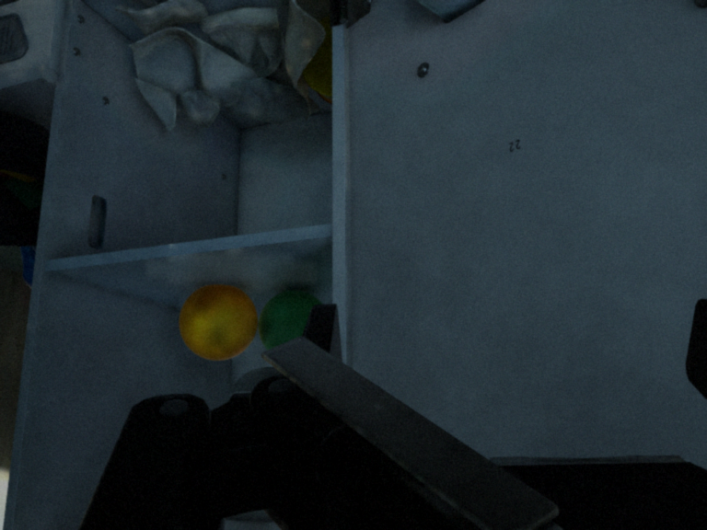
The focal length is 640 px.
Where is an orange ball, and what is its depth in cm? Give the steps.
Position in the image: (216, 309)
Edge pixels: (178, 322), (257, 322)
Size in pixels = 257 − 178 = 79 px
True size ≈ 6.4 cm
Distance = focal length × true size ÷ size in pixels = 640 × 6.4 ÷ 79 = 51.8 cm
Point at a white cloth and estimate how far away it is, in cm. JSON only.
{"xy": [266, 64], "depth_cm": 59.9}
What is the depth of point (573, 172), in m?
0.29
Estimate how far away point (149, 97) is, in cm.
59.1
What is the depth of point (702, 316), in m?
0.15
